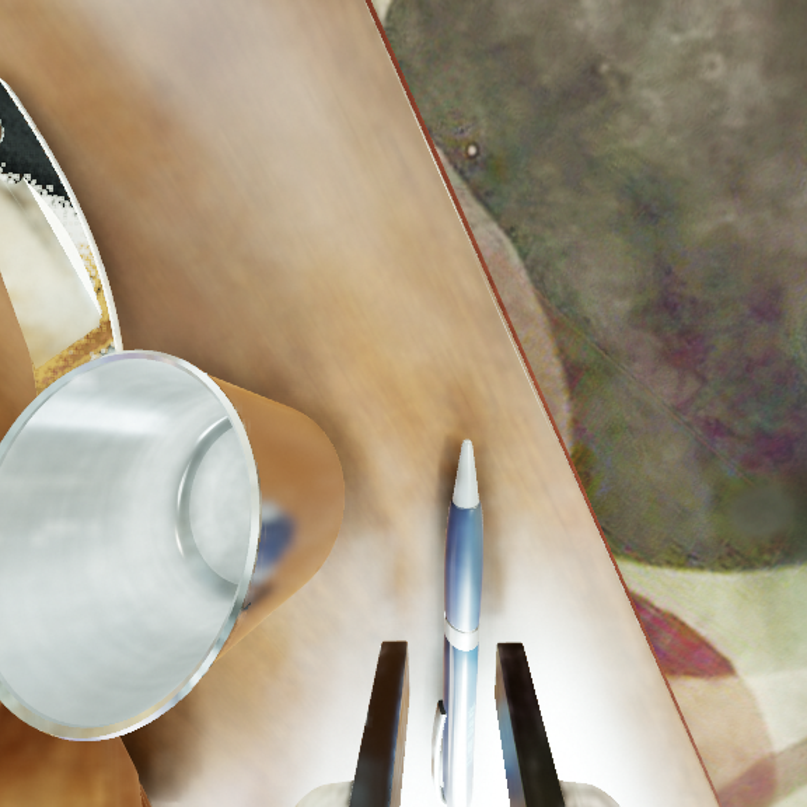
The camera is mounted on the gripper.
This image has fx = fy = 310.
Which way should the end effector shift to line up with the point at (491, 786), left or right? Right
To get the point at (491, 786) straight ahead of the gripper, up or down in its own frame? Down
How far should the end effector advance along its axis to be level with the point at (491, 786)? 9 mm
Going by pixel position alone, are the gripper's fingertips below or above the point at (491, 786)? Above
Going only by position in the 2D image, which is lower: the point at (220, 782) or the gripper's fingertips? The point at (220, 782)
